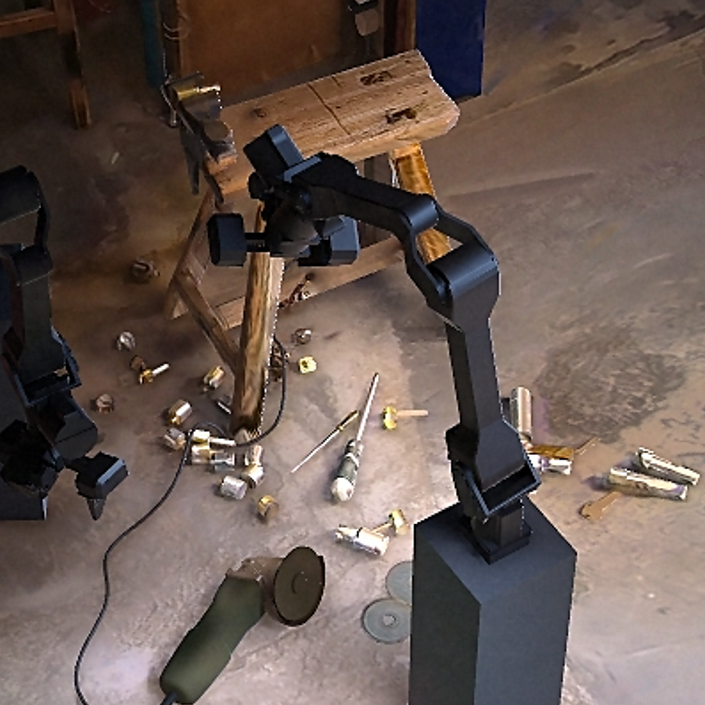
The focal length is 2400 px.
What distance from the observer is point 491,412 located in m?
2.731

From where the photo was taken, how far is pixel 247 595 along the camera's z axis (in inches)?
128.27

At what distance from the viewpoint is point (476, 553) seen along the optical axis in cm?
285.5

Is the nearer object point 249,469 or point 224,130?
point 224,130

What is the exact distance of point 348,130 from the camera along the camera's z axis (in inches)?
132.12

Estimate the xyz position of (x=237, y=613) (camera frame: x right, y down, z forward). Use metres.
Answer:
(-0.156, 0.352, 3.246)

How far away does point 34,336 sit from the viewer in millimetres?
2913

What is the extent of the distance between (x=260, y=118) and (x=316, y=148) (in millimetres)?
98

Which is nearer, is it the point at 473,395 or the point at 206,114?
the point at 473,395

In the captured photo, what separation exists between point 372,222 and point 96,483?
555 mm

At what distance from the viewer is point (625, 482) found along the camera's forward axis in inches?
137.08

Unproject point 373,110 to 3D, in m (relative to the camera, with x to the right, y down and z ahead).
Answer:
(0.030, -0.341, 3.383)

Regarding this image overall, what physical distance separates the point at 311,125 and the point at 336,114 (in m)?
0.041

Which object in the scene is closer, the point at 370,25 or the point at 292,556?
the point at 292,556

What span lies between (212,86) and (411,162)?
1.052 ft

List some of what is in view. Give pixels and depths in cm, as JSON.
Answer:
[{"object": "elongated metal cylinder", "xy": [613, 475], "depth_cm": 348.0}, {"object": "angle grinder", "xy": [245, 601], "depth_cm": 325.5}]

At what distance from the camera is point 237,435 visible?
11.556ft

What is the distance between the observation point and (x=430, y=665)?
303.2cm
